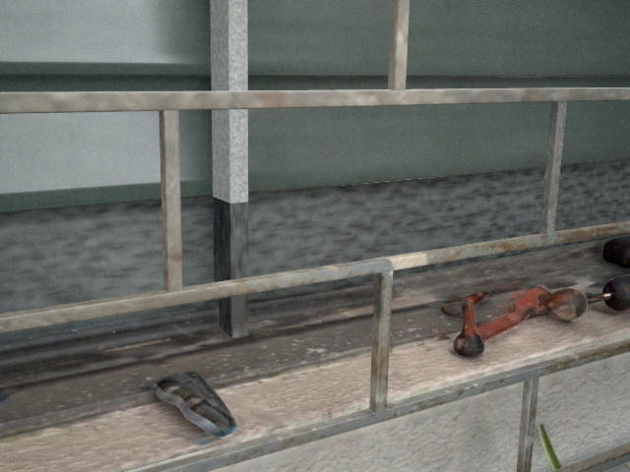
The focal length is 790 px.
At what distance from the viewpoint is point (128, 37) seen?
25.44 inches

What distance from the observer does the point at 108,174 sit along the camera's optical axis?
66.0 cm

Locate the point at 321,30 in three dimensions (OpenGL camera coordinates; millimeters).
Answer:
(6, 194, -744)

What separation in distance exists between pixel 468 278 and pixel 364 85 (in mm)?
258

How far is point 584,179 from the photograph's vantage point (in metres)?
1.004

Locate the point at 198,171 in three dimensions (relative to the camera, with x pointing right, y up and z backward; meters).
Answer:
(-0.104, 0.058, -0.703)

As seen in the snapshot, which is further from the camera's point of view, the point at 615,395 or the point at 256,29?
the point at 615,395

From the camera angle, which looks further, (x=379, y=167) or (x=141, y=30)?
(x=379, y=167)

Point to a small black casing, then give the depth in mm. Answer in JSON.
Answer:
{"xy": [178, 385], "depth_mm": 598}

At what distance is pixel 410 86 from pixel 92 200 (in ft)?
1.170

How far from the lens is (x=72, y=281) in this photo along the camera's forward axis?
66.5 cm

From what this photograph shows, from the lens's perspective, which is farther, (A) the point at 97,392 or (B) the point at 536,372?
(B) the point at 536,372

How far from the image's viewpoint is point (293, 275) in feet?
1.638

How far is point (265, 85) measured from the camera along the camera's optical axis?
0.733m

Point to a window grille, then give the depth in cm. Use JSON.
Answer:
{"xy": [98, 100], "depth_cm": 41.0}

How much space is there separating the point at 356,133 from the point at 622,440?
17.96 inches

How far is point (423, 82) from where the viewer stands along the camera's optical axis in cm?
83.4

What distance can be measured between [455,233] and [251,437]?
39.2 centimetres

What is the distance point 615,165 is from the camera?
103.5cm
